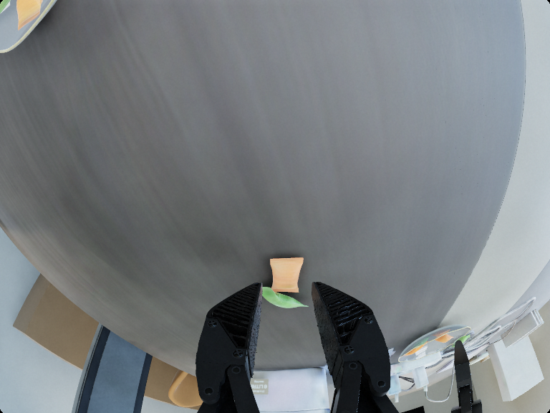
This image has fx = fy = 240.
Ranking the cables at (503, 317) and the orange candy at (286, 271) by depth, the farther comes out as the cables.
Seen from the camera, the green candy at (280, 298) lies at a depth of 7.4 in.
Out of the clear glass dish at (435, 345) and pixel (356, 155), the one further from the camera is the clear glass dish at (435, 345).
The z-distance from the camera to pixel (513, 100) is 3.5 in.
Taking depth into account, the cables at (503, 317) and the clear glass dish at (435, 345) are 11.0 in apart.
